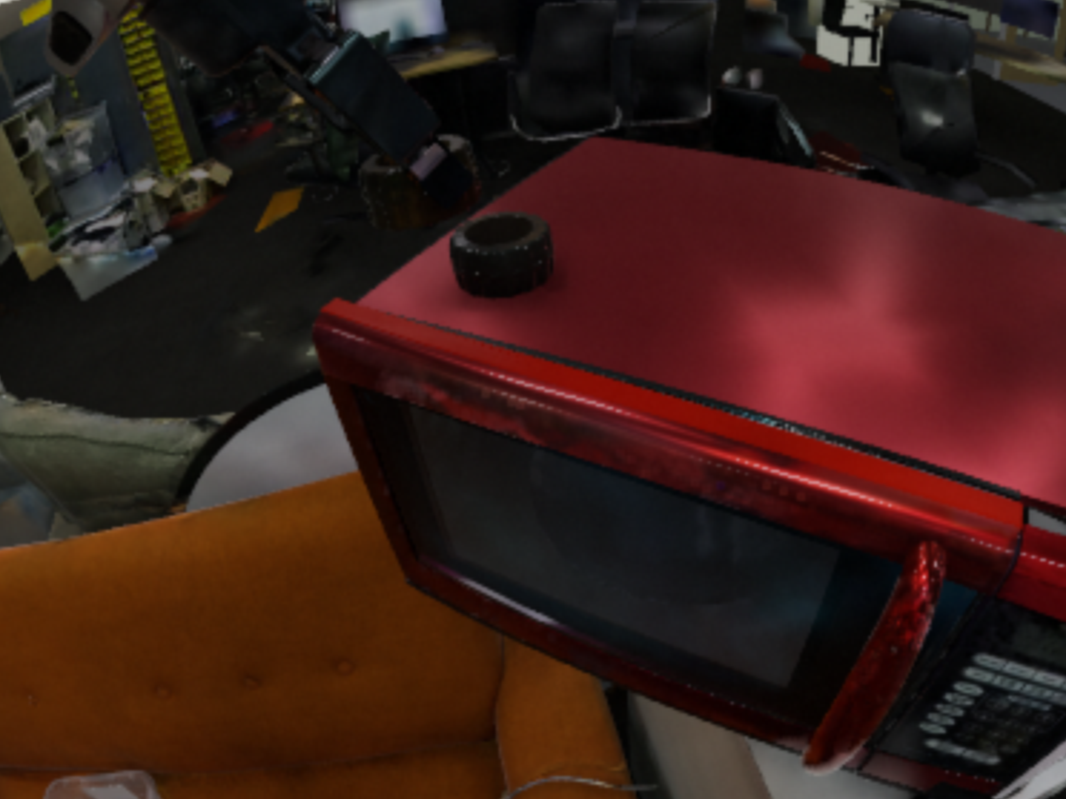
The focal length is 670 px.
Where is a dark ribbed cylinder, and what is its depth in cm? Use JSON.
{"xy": [505, 239], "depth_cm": 39.6}
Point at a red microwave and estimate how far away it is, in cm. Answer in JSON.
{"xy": [757, 422], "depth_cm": 28.3}
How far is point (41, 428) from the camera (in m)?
1.006
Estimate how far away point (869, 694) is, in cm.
26.3
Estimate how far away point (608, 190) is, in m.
0.481
